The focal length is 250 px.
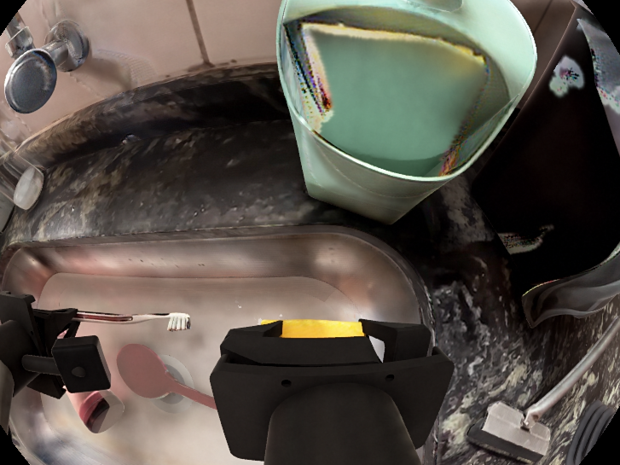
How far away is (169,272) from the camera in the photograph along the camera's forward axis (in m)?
0.241

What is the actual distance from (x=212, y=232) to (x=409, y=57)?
0.574 ft

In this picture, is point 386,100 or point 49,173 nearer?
point 386,100

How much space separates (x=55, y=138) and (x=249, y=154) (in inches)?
9.78

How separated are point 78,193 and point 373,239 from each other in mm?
309

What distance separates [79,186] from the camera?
0.629 feet

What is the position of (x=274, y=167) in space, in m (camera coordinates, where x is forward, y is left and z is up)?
(0.199, 0.030, 0.054)

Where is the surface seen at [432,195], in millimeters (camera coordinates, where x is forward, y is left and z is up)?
(195, -106, 31)

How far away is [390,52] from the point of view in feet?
0.299

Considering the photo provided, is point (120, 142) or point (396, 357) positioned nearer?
point (396, 357)

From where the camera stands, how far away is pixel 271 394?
3.24 inches

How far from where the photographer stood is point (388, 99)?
0.117 meters

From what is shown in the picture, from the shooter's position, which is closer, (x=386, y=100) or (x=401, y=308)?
(x=386, y=100)

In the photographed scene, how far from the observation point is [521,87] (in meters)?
0.068

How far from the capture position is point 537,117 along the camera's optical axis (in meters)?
0.096

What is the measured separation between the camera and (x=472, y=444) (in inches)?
4.71

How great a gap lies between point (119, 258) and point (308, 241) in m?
0.205
